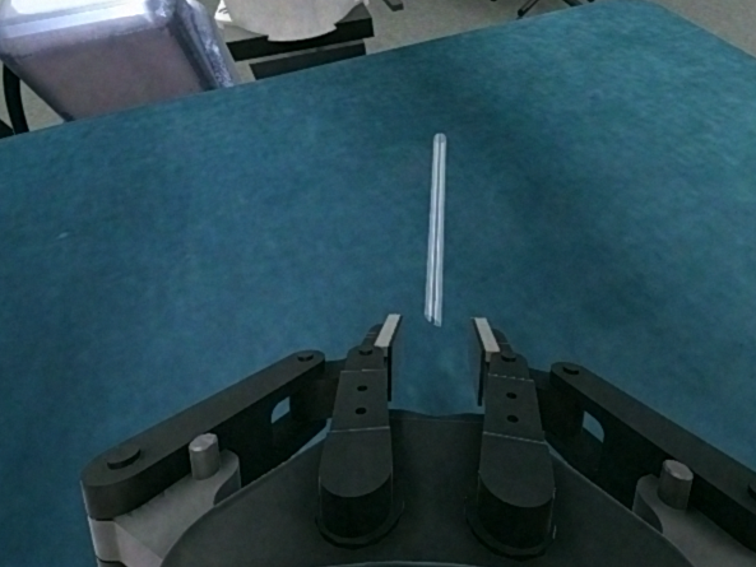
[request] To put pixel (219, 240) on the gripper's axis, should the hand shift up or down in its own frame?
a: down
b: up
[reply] b: up
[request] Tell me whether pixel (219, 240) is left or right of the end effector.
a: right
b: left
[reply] b: left
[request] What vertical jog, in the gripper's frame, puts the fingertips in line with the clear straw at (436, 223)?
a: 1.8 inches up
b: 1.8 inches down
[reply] a: 1.8 inches up
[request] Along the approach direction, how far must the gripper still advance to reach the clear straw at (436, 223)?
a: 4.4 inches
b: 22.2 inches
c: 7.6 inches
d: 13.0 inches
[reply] a: 4.4 inches
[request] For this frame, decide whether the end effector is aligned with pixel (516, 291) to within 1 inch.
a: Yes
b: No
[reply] b: No
